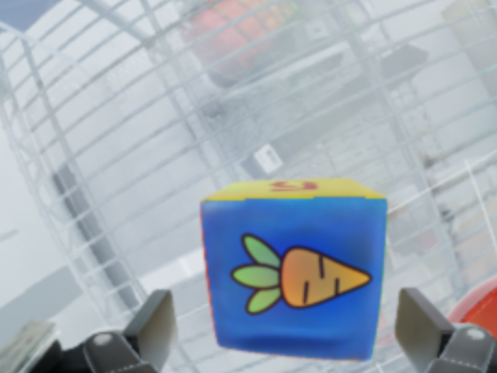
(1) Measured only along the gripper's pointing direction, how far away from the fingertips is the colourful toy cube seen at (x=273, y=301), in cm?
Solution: 0.6 cm
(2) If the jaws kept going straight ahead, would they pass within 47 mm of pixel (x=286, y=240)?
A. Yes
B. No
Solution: A.
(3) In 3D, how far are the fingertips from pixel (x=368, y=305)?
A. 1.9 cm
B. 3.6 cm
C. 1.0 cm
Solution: B.
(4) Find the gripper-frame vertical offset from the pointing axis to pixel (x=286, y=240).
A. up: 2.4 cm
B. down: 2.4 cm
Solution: A.
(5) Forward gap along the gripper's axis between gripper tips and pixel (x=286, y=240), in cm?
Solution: 0.6 cm
